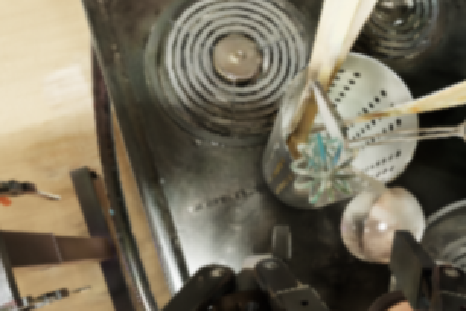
Tell me the along-axis distance from the gripper's tips to the wooden spatula at <337, 31>. Answer: 11.8 cm
I need to point straight at the oven door handle at <146, 290>. How much left/right, how much up/down? Answer: 22.3 cm left, then 20.3 cm down
From the wrist camera view, how far is the whisk at <322, 147> from the fingertips? Answer: 8.7 cm
How far in front of the end effector tip, along its axis, is the grey utensil at <329, 109>? Answer: 6.1 cm
